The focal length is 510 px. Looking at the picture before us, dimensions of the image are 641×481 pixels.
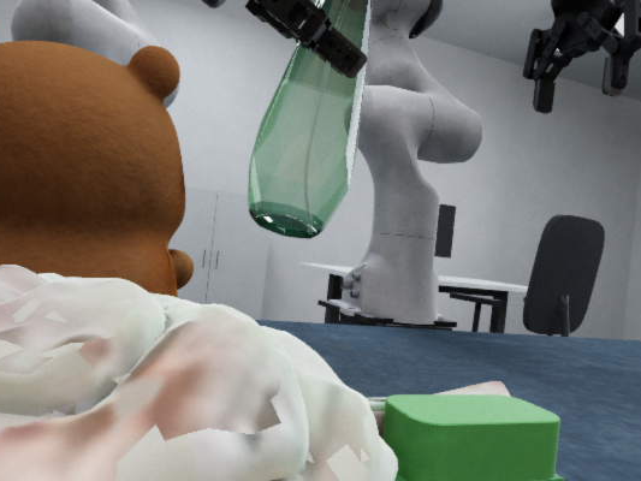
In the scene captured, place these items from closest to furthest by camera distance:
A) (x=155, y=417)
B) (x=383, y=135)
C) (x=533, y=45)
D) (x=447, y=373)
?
(x=155, y=417) → (x=447, y=373) → (x=533, y=45) → (x=383, y=135)

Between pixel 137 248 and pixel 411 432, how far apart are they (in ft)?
0.436

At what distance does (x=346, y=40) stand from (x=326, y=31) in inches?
0.78

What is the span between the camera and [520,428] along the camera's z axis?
0.544 feet

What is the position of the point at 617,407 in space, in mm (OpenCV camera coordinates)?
(252, 141, 436)

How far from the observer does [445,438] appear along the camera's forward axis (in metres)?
0.156

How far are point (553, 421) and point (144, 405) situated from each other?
15.0cm

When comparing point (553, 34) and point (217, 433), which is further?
point (553, 34)

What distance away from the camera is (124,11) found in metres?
0.715

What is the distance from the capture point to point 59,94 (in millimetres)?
187

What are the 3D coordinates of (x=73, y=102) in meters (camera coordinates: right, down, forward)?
(-0.092, -0.051, 0.189)

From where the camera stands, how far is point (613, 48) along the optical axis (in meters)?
0.527

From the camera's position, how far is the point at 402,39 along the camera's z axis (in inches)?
37.98

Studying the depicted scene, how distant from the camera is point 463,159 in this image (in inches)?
35.53

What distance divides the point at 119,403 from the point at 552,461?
0.156 meters

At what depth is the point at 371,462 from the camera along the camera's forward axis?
0.298ft

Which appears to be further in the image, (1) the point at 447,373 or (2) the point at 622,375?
(2) the point at 622,375
